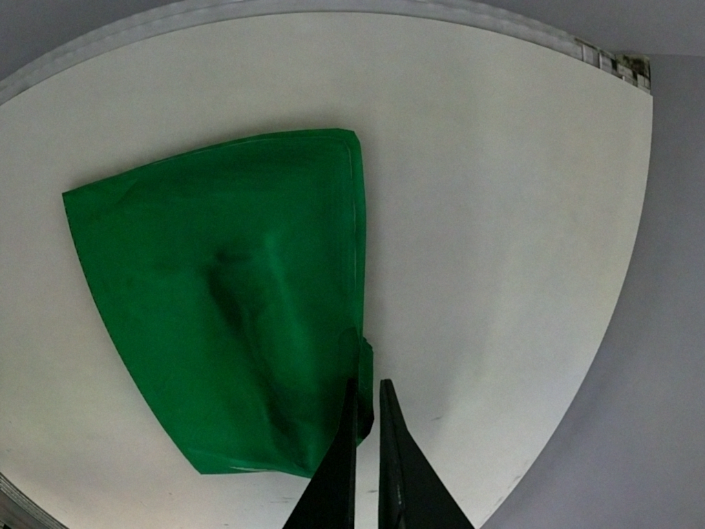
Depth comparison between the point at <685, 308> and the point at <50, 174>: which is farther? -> The point at <685, 308>.
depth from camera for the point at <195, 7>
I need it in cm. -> 10.4cm.
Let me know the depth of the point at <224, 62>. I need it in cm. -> 8.5cm.
